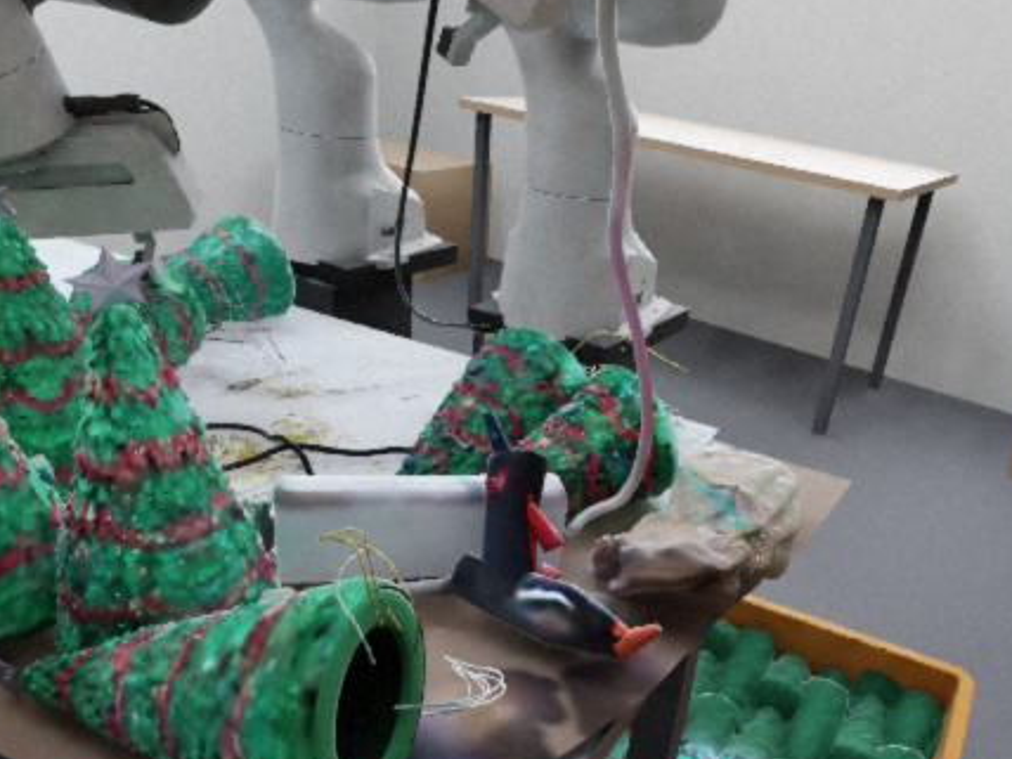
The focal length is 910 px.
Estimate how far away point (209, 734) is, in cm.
35.1
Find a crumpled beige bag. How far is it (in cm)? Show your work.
Location: (722, 488)
Edges: (669, 495), (796, 533)
Span in the image = √((796 - 669)² + (533 - 495)²) = 133 px
Real span ≈ 8.9 cm
Depth = focal length · real span / span in the image = 910 · 8.9 / 133 = 60.9 cm
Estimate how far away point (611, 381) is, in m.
0.643
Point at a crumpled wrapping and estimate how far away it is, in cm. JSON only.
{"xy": [665, 556], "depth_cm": 52.8}
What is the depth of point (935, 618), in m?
1.958
